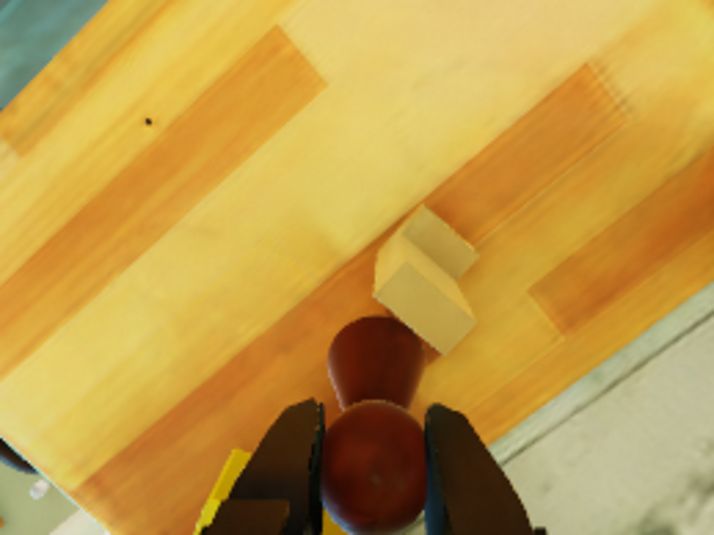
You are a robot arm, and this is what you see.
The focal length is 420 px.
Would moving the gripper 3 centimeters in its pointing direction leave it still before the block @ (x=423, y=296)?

no

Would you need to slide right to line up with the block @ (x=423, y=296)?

yes

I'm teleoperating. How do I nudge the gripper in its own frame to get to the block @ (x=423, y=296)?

1.4 centimeters to the right, 4.0 centimeters up and 1.1 centimeters forward

